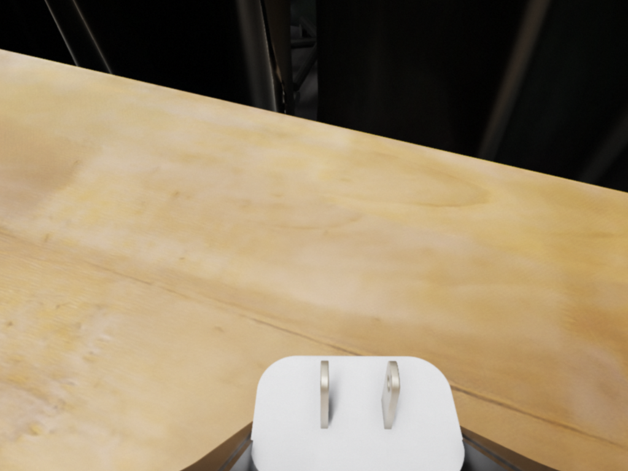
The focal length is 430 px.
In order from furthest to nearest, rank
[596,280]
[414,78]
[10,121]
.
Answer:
1. [10,121]
2. [414,78]
3. [596,280]

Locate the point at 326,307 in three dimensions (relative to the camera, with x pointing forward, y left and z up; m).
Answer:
(0.195, -0.006, -0.032)

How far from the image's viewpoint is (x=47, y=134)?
0.897 ft

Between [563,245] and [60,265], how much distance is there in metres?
0.250

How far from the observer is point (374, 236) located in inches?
8.79

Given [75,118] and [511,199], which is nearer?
[511,199]

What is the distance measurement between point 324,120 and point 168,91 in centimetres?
11.5

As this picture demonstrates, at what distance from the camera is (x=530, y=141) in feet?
1.073

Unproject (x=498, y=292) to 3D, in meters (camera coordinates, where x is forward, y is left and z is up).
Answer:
(0.202, -0.086, -0.027)

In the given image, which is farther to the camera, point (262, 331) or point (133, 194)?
point (133, 194)

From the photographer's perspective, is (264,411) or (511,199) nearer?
(264,411)

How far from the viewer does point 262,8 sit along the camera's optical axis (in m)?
0.230

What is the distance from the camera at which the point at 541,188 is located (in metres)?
0.249

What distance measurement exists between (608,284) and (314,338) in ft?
0.469

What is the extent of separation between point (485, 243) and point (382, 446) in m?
0.160

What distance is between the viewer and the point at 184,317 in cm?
19.1

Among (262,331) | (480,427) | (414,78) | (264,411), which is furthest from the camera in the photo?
(414,78)

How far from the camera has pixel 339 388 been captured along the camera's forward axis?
9.4 centimetres

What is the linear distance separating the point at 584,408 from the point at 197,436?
147mm

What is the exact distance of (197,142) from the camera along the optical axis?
0.272 metres

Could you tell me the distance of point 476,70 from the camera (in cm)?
23.2

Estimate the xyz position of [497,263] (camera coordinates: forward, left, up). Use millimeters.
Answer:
(213, -91, -14)

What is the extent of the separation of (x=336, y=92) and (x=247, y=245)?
13.1cm
